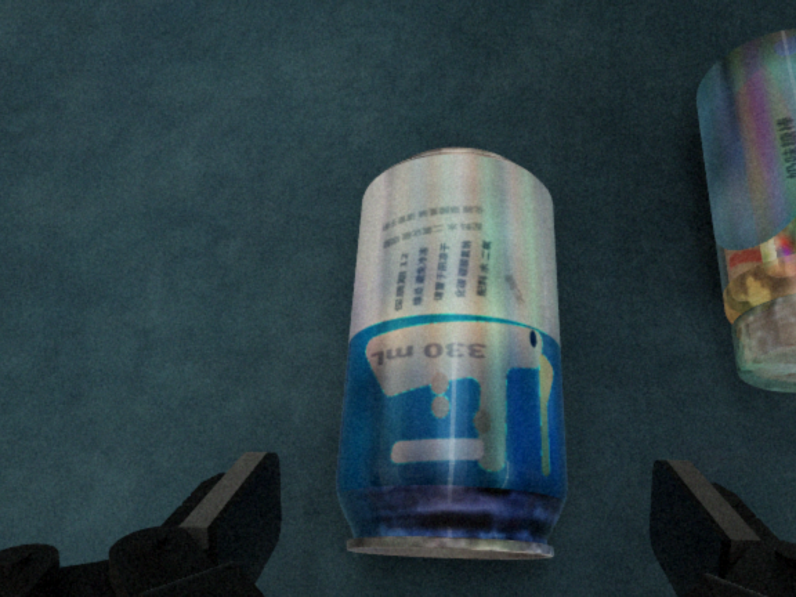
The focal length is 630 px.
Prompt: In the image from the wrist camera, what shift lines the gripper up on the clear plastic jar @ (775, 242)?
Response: Adjust 3.8 inches right and 2.2 inches up.

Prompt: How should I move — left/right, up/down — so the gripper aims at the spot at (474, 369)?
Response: Jog 0.1 inches right and 1.0 inches up.

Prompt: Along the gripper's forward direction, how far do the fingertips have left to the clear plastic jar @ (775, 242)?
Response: 2.2 inches in the pointing direction.

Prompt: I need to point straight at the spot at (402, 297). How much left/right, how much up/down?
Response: Correction is 0.6 inches left and 1.6 inches up.

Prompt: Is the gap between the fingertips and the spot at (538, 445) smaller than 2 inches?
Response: Yep.

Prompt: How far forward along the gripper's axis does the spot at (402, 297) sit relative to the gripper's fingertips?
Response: About 0.9 inches, forward only.

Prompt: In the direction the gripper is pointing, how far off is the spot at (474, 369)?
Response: 0.4 inches or so.

